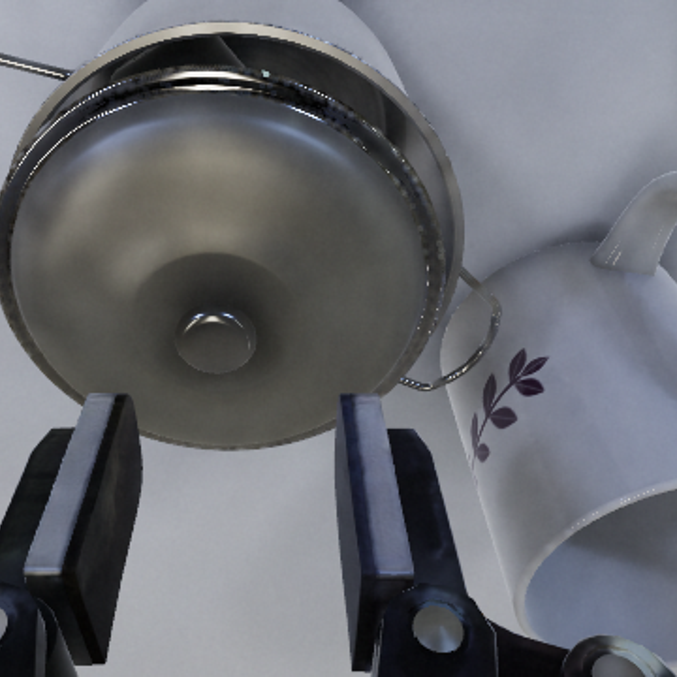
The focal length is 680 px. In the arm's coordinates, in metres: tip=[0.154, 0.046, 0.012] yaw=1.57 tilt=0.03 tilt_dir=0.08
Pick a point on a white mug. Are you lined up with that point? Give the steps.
White mug: pixel (598, 514)
Going straight down, the gripper lands at: (241, 357)
Offset right in the picture ≈ 0.077 m
Offset up in the picture ≈ -0.035 m
Picture right, in the arm's axes = (cos(yaw), sin(yaw)) = (cos(1.57), sin(1.57)) = (0.001, 1.000)
Picture up, in the arm's axes = (-sin(yaw), cos(yaw)) = (-1.000, 0.001)
Move = offset right * picture right + offset up * picture up = 0.077 * (0.001, 1.000) + (-0.035) * (-1.000, 0.001) = (0.035, 0.077) m
New position = tip + move = (0.154, 0.046) + (0.035, 0.077) = (0.189, 0.123) m
Length of the move = sqrt(0.035^2 + 0.077^2) = 0.085 m
Lined up (within 0.02 m)? 0.085 >= 0.02, so no
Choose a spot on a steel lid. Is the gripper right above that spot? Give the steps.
Steel lid: pixel (110, 275)
Going straight down, the gripper lands at: (241, 357)
Offset right in the picture ≈ -0.025 m
Offset up in the picture ≈ 0.015 m
Picture right, in the arm's axes = (cos(yaw), sin(yaw)) = (cos(1.57), sin(1.57)) = (0.001, 1.000)
Picture up, in the arm's axes = (-sin(yaw), cos(yaw)) = (-1.000, 0.001)
Move = offset right * picture right + offset up * picture up = -0.025 * (0.001, 1.000) + 0.015 * (-1.000, 0.001) = (-0.015, -0.025) m
New position = tip + move = (0.154, 0.046) + (-0.015, -0.025) = (0.139, 0.021) m
Length of the move = sqrt((-0.015)^2 + (-0.025)^2) = 0.029 m
Lined up (within 0.02 m)? 0.029 >= 0.02, so no
